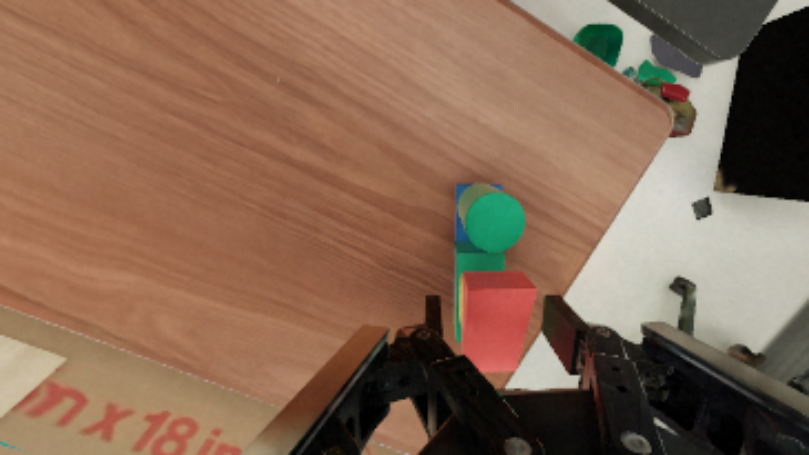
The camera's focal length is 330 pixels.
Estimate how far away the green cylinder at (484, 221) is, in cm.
15.7
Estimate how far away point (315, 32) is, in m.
0.199
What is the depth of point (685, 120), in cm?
88.9
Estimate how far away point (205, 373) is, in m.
0.261
